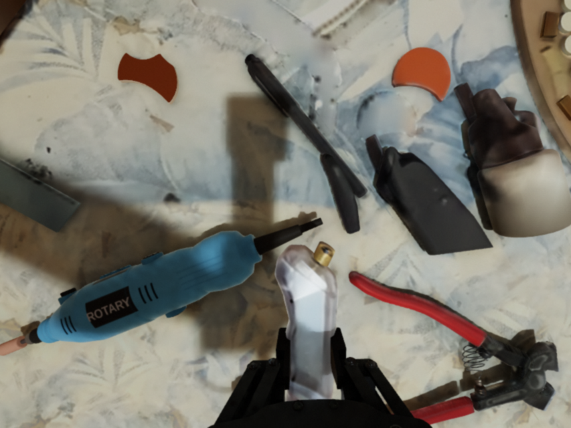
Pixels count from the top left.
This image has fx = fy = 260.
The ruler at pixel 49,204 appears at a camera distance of 0.235 m.
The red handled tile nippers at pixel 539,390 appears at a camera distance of 0.207 m.
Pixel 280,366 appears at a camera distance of 0.138 m.
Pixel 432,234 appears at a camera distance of 0.208 m.
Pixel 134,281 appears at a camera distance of 0.198 m.
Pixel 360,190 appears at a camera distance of 0.216 m.
